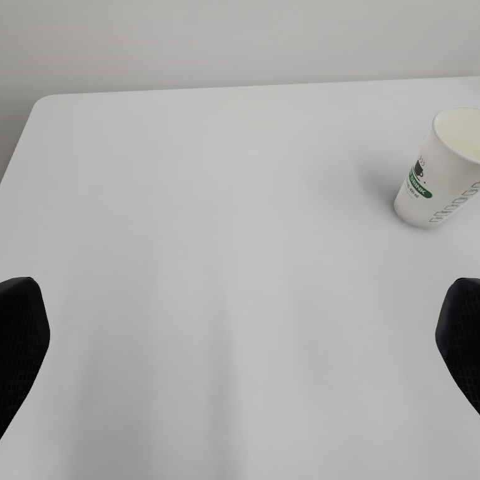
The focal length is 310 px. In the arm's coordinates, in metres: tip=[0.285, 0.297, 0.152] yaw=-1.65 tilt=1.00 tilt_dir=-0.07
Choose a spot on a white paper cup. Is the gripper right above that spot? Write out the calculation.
White paper cup: pixel (438, 177)
Going straight down, the gripper lands at: (227, 403)
Offset right in the image: about 0.211 m
Offset up in the image: about 0.192 m
Image right, in the arm's axes = (cos(yaw), sin(yaw)) = (cos(-1.65), sin(-1.65)) = (-0.079, -0.997)
Image up, in the arm's axes = (-sin(yaw), cos(yaw)) = (0.997, -0.079)
Move = offset right * image right + offset up * image up = 0.211 * (-0.079, -0.997) + 0.192 * (0.997, -0.079) = (0.175, -0.226) m
Target = tip + move = (0.285, 0.297) + (0.175, -0.226) = (0.460, 0.071) m
Distance to move = sqrt(0.175^2 + (-0.226)^2) = 0.286 m
Lined up (within 0.02 m)? 0.286 >= 0.02, so no
